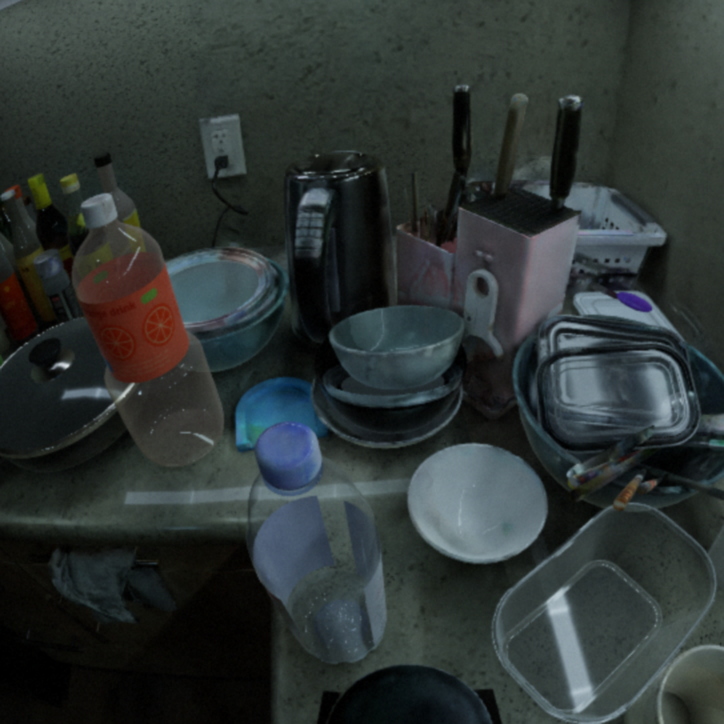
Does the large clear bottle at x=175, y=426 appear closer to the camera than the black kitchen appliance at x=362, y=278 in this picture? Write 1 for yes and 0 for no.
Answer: 1
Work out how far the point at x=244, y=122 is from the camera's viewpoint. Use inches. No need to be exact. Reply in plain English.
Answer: From the lens, the point at x=244, y=122 is about 31 inches away.
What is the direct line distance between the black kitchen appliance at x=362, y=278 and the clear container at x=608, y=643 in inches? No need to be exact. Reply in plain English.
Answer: The Euclidean distance from the black kitchen appliance at x=362, y=278 to the clear container at x=608, y=643 measures 19 inches.
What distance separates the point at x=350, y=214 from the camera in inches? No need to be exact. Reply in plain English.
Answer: From the lens, the point at x=350, y=214 is about 22 inches away.
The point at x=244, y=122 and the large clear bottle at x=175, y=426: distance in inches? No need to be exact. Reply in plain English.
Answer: The distance separating the point at x=244, y=122 and the large clear bottle at x=175, y=426 is roughly 22 inches.
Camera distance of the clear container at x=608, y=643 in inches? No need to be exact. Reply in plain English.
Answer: Seen from the camera, the clear container at x=608, y=643 lies at a depth of 14 inches.
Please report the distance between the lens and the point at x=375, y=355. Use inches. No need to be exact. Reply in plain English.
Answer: In this image, the depth of the point at x=375, y=355 is roughly 19 inches.
